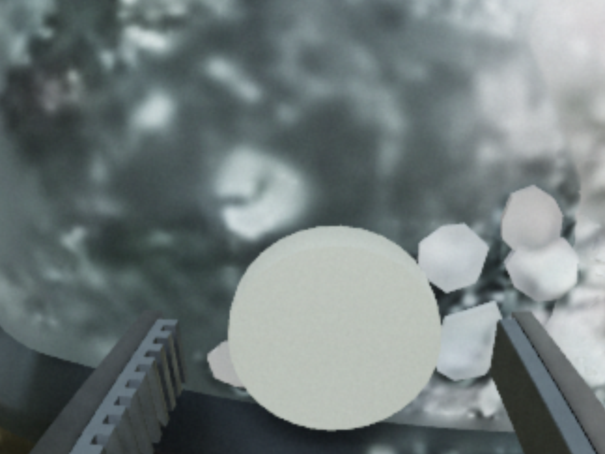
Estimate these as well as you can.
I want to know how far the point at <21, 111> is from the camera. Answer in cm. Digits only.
8.7

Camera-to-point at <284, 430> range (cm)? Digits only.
10.1

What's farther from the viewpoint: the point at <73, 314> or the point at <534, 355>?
point at <73, 314>

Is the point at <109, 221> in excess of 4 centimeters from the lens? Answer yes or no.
Yes.

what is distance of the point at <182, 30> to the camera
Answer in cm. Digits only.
8.1

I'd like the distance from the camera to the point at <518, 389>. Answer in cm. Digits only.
6.7

